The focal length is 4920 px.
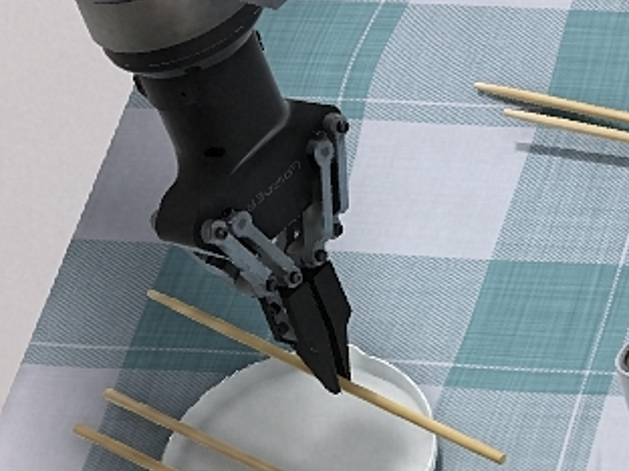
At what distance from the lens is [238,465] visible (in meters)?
2.115

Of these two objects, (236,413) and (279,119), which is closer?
(279,119)

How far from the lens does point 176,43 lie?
6.418 feet

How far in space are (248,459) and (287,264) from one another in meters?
0.111

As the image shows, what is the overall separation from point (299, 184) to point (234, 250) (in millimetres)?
48

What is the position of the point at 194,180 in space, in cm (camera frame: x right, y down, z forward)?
(-4.9, -2.3, 200.4)

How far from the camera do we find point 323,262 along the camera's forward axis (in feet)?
6.750

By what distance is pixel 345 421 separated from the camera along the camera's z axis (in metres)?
2.116

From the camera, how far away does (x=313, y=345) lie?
205.6 centimetres

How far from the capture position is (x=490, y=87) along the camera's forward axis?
222.9cm

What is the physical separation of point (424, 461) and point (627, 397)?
19.2 centimetres

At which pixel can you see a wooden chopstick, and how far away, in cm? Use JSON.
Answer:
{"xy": [345, 387], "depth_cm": 207.7}

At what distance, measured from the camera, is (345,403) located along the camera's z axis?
2.123 meters

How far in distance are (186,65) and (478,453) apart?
21.1cm

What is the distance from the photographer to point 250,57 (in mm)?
1989

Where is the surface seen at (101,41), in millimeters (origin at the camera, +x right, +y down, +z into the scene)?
(-85, -78, 1972)
